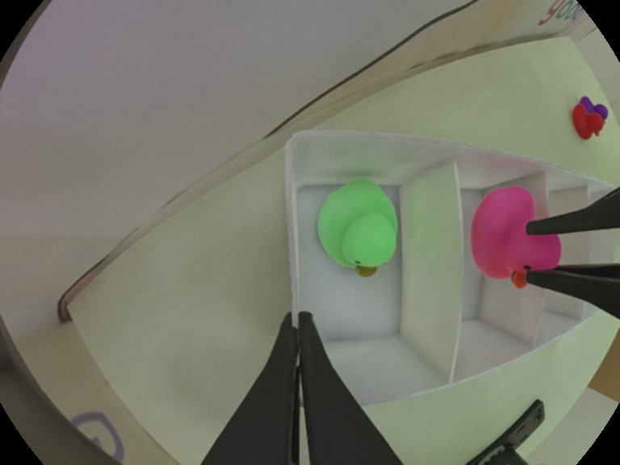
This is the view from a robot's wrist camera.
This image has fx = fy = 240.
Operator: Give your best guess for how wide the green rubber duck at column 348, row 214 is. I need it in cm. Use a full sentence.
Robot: The true width of the green rubber duck at column 348, row 214 is 4.9 centimetres.
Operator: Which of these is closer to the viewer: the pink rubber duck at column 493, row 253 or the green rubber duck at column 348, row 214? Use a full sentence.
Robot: Out of the pink rubber duck at column 493, row 253 and the green rubber duck at column 348, row 214, closest to the camera is the pink rubber duck.
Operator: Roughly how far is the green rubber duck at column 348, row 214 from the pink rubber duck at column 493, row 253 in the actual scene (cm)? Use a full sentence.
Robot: The green rubber duck at column 348, row 214 and the pink rubber duck at column 493, row 253 sit about 8.1 centimetres from each other.
